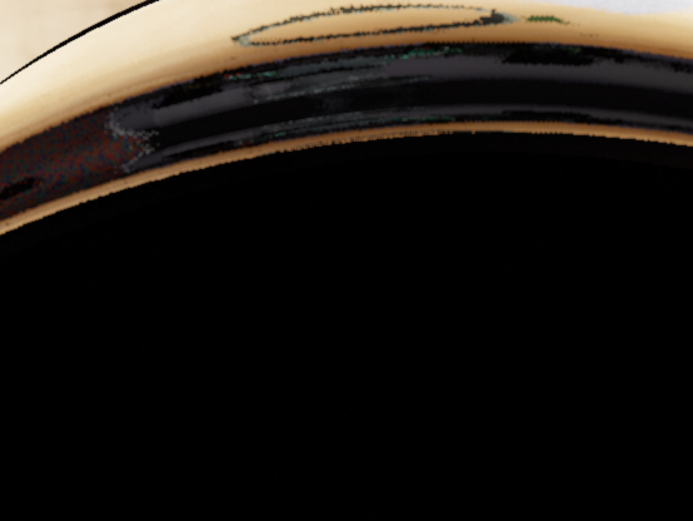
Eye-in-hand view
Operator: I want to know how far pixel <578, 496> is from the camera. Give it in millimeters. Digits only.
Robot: 109
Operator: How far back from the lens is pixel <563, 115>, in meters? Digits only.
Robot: 0.020
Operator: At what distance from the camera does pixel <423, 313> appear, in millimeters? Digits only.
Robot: 140
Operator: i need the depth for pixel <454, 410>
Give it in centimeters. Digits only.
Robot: 14.3
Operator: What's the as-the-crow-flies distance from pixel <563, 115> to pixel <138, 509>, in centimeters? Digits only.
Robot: 8.8
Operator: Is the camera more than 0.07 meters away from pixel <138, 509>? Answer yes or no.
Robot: yes
